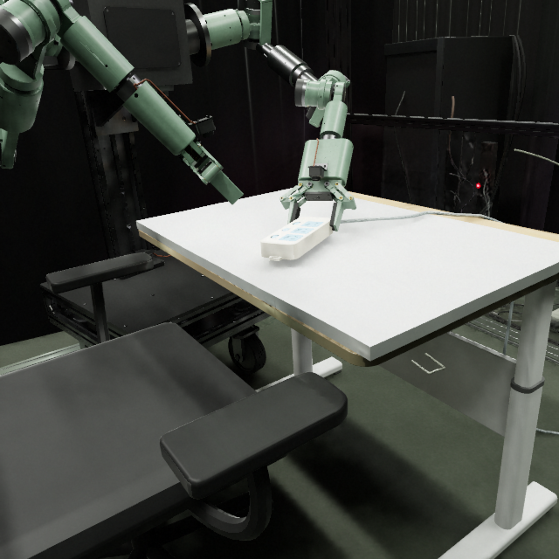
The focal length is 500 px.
> Say the depth of the white power strip at pixel (287, 247). Report lengths in meters. Tell me briefly.
It's roughly 0.82 m from the lens.
> Which lies at a shorter distance from the camera: point (37, 9) or point (13, 265)? Tell me briefly.
The nearer one is point (37, 9).
> How far is point (94, 435) from me, looking through this camera? Report lengths in meters. Tell me briefly.
It's 0.77 m away.
> Camera distance of point (215, 370)? Report lengths in meters. Tell me briefly.
Approximately 0.92 m.
> How far is point (215, 370) located from the white power strip at pixel (287, 247)? Report lengths in meters. Tell me briefly.
roughly 0.28 m
